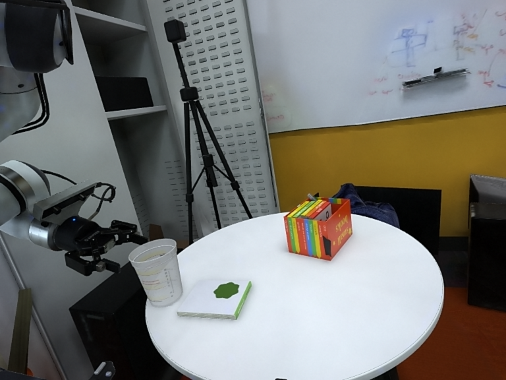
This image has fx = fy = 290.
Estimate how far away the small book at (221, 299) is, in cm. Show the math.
Real size ~ 12.1 cm
Edges: (185, 299), (245, 300)
Size in pixels = sqrt((245 - 185)**2 + (300 - 299)**2) = 60 px
Distance = focal length * real size / size in pixels = 290 * 12.1 / 60 = 58.5 cm
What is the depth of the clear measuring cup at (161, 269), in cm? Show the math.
Real size ~ 13.5 cm
Edges: (148, 242), (176, 300)
Size in pixels = sqrt((176 - 148)**2 + (300 - 242)**2) = 64 px
Distance = focal length * real size / size in pixels = 290 * 13.5 / 64 = 61.2 cm
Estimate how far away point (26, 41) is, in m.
0.302
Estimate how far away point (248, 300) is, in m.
0.558
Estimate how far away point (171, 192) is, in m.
2.085
